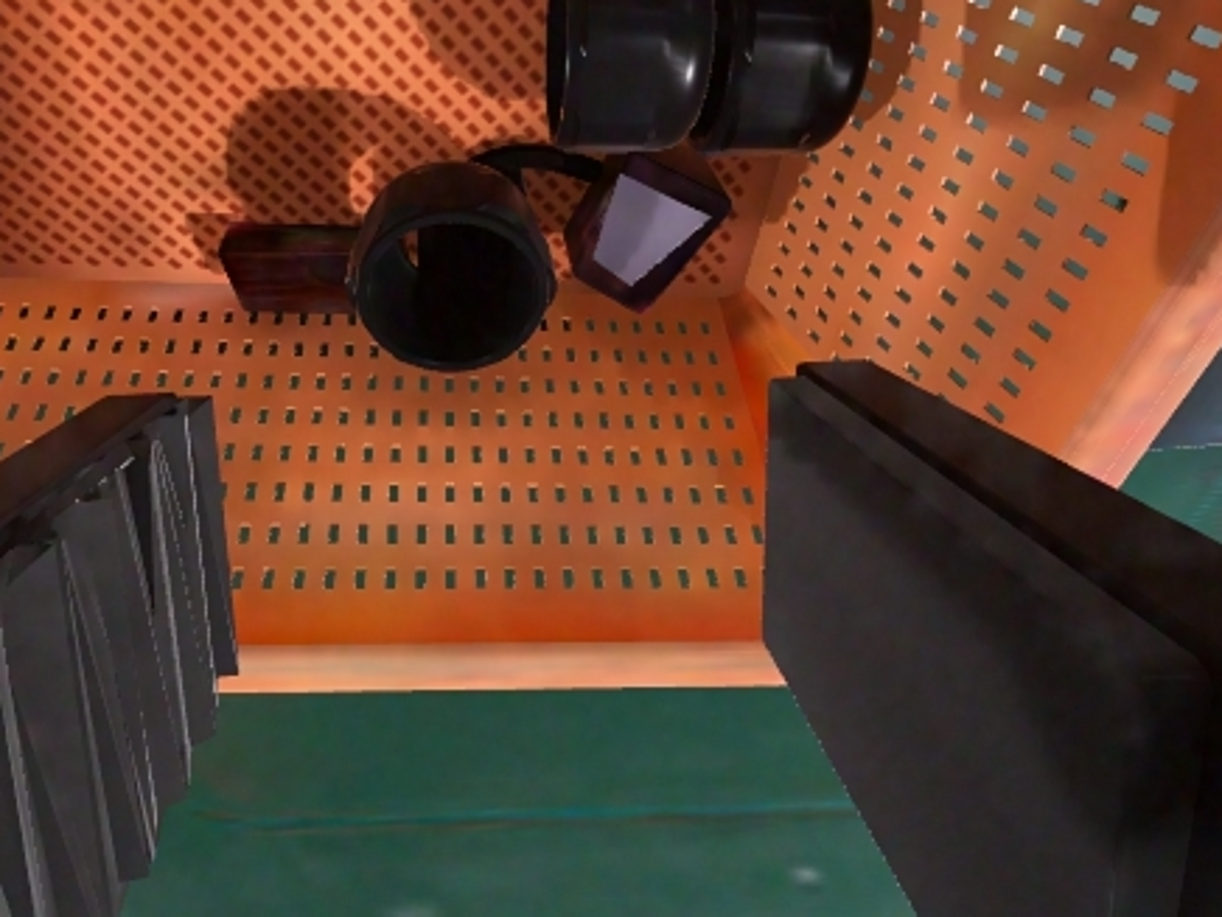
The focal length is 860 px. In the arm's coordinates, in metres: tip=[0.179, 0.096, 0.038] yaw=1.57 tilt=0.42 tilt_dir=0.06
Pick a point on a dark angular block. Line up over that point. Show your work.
Dark angular block: at (609, 239)
Going straight down, the gripper lands at: (459, 65)
Gap right in the picture ≈ 0.030 m
Gap up in the picture ≈ -0.031 m
Picture right, in the arm's axes = (cos(yaw), sin(yaw)) = (cos(1.57), sin(1.57)) = (0.001, 1.000)
Picture up, in the arm's axes = (-sin(yaw), cos(yaw)) = (-1.000, 0.001)
Move = gap right * picture right + gap up * picture up = 0.030 * (0.001, 1.000) + (-0.031) * (-1.000, 0.001) = (0.031, 0.030) m
Goal = tip + move = (0.179, 0.096) + (0.031, 0.030) = (0.210, 0.126) m
Distance to move = sqrt(0.031^2 + 0.030^2) = 0.043 m
Already lined up (within 0.02 m)? 0.043 >= 0.02, so no
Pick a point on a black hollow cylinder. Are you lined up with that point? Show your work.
Black hollow cylinder: at (519, 276)
Going straight down, the gripper lands at: (459, 65)
Gap right in the picture ≈ 0.010 m
Gap up in the picture ≈ -0.038 m
Picture right, in the arm's axes = (cos(yaw), sin(yaw)) = (cos(1.57), sin(1.57)) = (0.001, 1.000)
Picture up, in the arm's axes = (-sin(yaw), cos(yaw)) = (-1.000, 0.001)
Move = gap right * picture right + gap up * picture up = 0.010 * (0.001, 1.000) + (-0.038) * (-1.000, 0.001) = (0.038, 0.010) m
Goal = tip + move = (0.179, 0.096) + (0.038, 0.010) = (0.217, 0.106) m
Distance to move = sqrt(0.038^2 + 0.010^2) = 0.039 m
Lined up (within 0.02 m)? 0.039 >= 0.02, so no
